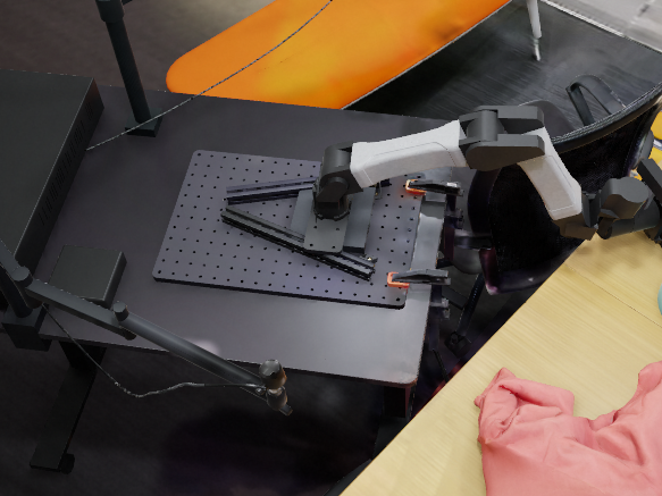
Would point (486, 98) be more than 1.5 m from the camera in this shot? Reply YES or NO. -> YES
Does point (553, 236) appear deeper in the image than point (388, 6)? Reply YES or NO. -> NO
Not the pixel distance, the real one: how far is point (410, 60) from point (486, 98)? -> 0.47 m
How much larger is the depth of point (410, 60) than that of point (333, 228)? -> 0.93 m
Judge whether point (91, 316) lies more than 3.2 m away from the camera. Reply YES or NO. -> NO
